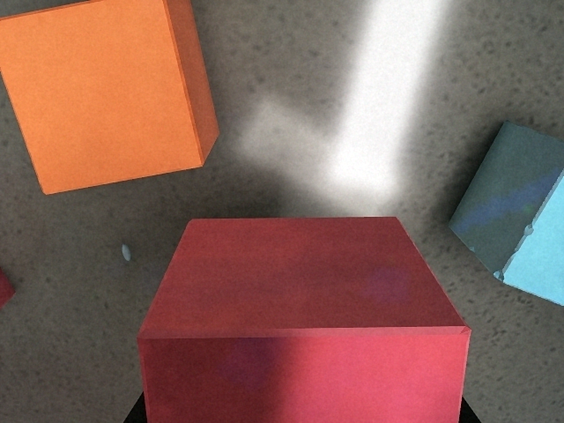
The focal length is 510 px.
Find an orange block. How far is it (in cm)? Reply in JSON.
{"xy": [133, 99], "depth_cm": 16.6}
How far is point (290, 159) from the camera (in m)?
0.23
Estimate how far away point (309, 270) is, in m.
0.11
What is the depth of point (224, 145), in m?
0.23
